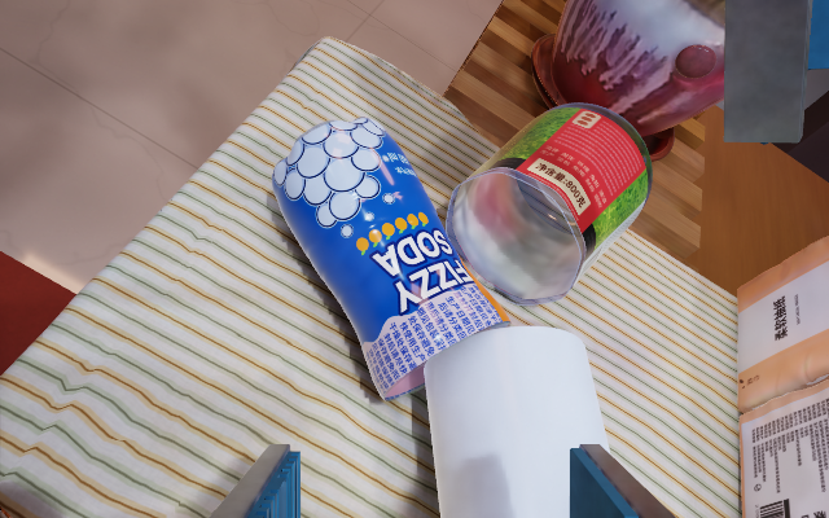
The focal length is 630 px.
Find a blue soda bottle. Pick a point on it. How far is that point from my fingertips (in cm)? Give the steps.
Where the fingertips would meet: at (434, 485), depth ≈ 17.6 cm
Blue soda bottle: at (368, 198), depth ≈ 28.0 cm
Forward = object depth - fingertip depth = 28.0 - 17.6 = 10.4 cm
Right of the fingertips ≈ -2.6 cm
Down from the fingertips ≈ -8.9 cm
Total distance = √(forward² + right² + down²) = √(10.4² + (-2.6)² + (-8.9)²) = 13.9 cm
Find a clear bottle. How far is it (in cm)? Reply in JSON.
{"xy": [534, 241], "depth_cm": 40.7}
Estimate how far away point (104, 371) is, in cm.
25.6
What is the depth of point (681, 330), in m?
0.425
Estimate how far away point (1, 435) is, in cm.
22.9
